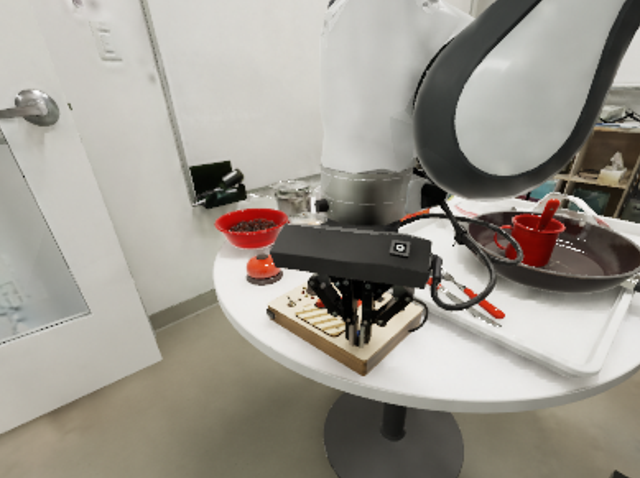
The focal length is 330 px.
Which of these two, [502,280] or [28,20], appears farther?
[28,20]

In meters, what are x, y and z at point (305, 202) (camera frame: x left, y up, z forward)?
(0.030, 0.079, 0.895)

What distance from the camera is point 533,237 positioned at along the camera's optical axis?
1.966 feet

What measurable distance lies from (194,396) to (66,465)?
16.27 inches

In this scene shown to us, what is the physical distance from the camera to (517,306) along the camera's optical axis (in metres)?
0.517

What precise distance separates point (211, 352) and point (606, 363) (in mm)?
1446

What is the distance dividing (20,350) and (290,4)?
178.1 cm

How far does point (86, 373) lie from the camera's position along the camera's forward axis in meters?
1.274

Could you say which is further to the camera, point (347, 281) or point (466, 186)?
point (347, 281)

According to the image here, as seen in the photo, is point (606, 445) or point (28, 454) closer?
point (606, 445)

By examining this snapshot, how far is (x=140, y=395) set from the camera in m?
1.284

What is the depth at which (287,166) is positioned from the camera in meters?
1.938

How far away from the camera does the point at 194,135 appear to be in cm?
156.1

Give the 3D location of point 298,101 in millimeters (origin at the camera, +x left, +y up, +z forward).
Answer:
(91, 689, 1885)

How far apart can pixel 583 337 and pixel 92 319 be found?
1.459 meters

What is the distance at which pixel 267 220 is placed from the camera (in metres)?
0.834

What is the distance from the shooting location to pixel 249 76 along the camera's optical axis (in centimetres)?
166.9
